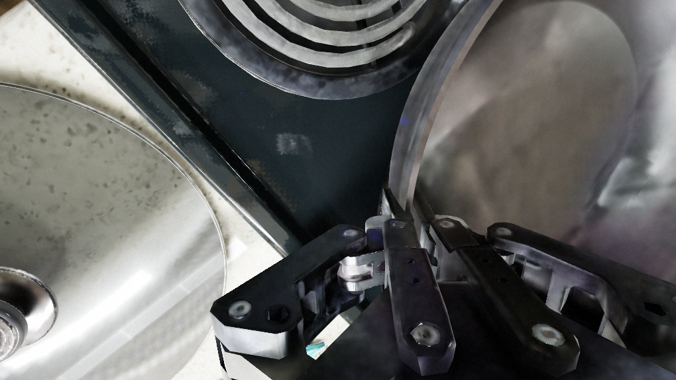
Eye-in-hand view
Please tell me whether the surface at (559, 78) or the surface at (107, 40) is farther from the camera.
surface at (559, 78)
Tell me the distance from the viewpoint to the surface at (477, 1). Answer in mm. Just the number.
132
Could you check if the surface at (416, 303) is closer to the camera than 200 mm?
yes
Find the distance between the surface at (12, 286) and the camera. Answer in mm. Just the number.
201
